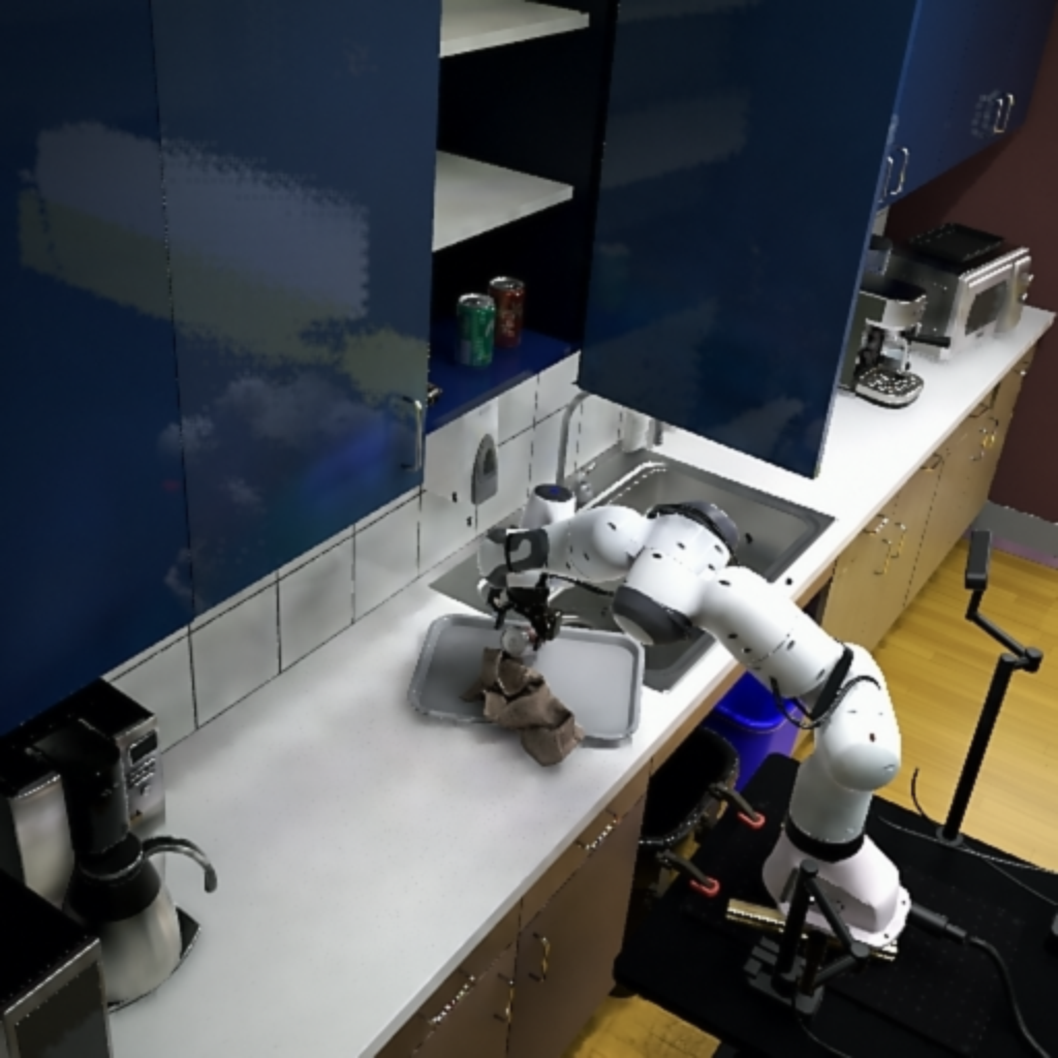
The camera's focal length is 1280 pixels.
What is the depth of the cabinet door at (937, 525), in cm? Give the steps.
Actual span ≈ 60.6 cm
Opposite edges: (908, 605), (976, 422)
Span in pixels = √((976 - 908)² + (605 - 422)²) = 195 px
Depth = focal length × actual span / span in pixels = 1280 × 60.6 / 195 = 397.8 cm
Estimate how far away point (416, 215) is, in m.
1.580
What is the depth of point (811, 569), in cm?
277.4
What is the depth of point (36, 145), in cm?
109.7
